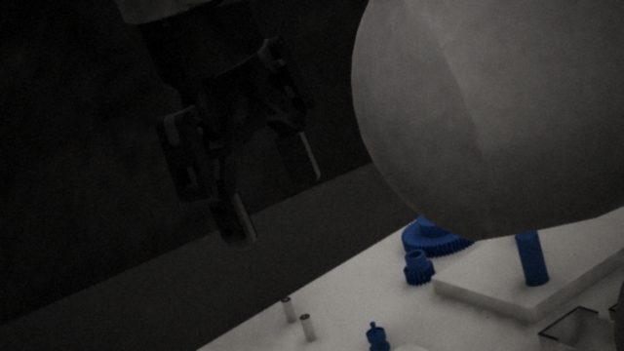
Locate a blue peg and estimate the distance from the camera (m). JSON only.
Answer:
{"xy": [528, 248], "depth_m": 1.109}

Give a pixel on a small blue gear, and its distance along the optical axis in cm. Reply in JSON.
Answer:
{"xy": [414, 273], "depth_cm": 119.9}

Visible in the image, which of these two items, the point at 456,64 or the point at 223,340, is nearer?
the point at 456,64

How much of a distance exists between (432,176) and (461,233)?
0.106 feet

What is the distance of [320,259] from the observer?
130.5 cm

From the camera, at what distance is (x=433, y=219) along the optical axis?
1.834 ft

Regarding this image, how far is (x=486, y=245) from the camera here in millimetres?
1200

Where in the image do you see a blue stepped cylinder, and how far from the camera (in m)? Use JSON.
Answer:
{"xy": [377, 332], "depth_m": 1.121}

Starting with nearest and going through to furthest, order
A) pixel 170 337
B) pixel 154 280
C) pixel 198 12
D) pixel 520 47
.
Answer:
pixel 520 47 → pixel 198 12 → pixel 170 337 → pixel 154 280

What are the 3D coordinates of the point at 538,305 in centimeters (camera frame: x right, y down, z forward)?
(15.2, 8.8, 109.7)

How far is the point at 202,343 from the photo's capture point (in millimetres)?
1227

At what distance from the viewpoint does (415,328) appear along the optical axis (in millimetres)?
1143

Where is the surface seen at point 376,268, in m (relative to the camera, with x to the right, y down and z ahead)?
(0.050, 0.071, 1.247)

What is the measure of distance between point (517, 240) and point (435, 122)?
1.966 ft

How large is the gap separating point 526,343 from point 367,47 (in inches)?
22.34

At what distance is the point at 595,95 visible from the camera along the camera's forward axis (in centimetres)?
51.9

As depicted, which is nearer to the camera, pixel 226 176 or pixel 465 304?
pixel 226 176

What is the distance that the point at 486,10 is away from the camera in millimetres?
520

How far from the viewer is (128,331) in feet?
4.210
